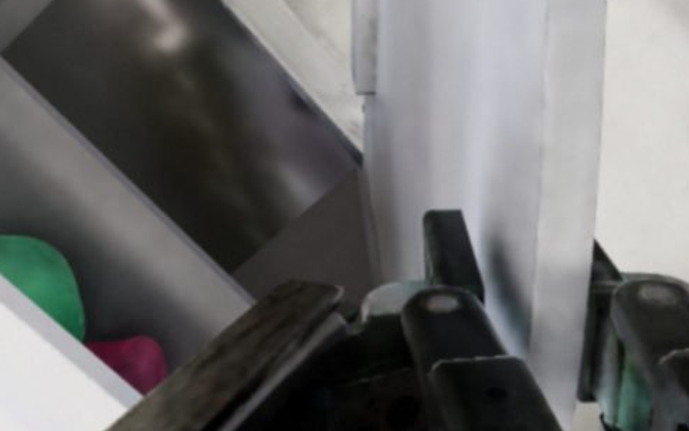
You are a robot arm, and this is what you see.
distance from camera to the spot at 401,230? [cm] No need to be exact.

35 centimetres

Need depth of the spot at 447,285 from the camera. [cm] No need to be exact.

13 centimetres

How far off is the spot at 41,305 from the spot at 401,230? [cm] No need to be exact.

14 centimetres

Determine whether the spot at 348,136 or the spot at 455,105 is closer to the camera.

the spot at 455,105

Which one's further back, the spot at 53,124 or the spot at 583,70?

the spot at 53,124

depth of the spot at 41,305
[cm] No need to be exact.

32 centimetres

